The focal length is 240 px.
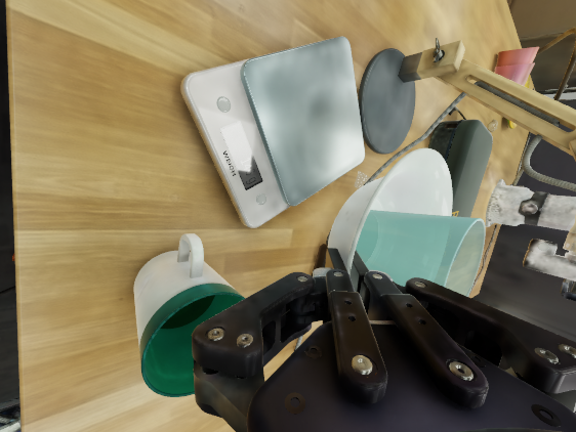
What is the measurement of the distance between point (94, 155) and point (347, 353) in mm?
216

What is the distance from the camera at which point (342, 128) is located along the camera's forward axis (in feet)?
0.962

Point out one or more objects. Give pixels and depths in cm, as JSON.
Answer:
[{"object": "pink cup", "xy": [511, 54], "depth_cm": 55.6}]

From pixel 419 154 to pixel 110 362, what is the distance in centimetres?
31.3

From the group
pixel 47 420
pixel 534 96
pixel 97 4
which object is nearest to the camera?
pixel 97 4

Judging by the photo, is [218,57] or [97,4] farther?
[218,57]

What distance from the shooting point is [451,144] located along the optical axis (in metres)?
0.446

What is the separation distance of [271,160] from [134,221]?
136 mm

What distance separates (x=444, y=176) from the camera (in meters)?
0.194

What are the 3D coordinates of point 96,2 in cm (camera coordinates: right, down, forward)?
(-12.7, -14.3, 16.7)

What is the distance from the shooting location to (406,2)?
13.76 inches

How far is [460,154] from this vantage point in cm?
43.3

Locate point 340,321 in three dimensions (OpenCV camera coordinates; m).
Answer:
(0.017, 0.035, 0.075)

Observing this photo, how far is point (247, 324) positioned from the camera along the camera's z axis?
79 millimetres

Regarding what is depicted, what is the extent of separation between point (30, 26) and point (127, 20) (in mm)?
55

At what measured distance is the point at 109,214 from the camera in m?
0.195

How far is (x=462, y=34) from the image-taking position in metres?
0.469
